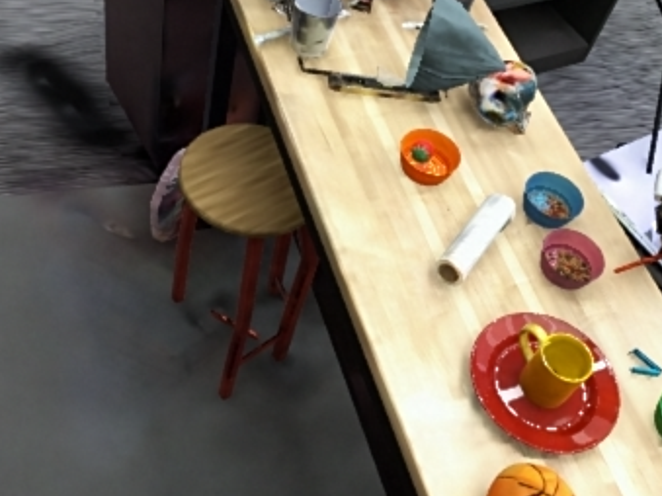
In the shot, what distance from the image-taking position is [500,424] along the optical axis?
129.7 cm

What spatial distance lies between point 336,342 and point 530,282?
0.809 metres

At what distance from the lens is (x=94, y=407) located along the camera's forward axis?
7.381 feet

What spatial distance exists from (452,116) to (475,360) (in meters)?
0.595

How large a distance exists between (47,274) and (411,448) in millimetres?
1545

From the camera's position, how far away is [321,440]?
230.8 centimetres

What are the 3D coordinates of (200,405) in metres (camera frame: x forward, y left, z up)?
(2.308, 0.356, -0.431)

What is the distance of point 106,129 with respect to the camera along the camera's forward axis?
286.9 cm

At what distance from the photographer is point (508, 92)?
168.1 cm

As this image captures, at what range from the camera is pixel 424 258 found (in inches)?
59.18

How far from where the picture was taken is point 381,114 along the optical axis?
1.708m

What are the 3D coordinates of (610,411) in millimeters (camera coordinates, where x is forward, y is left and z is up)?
(1358, -456, -266)

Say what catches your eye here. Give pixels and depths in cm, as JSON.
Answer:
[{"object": "yellow mug", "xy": [541, 368], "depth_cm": 129.5}, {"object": "orange bowl", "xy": [444, 145], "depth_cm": 164.7}, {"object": "tapered container", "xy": [313, 0], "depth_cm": 175.1}, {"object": "round orange toy", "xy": [532, 491], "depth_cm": 114.9}, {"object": "stool", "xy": [239, 196], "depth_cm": 191.7}]

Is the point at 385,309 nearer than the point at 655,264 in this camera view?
Yes

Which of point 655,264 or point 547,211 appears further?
point 655,264

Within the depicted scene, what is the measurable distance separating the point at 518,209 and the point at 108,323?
1301 millimetres

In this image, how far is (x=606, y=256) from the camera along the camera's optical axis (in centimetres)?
159.7

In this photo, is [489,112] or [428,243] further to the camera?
[489,112]
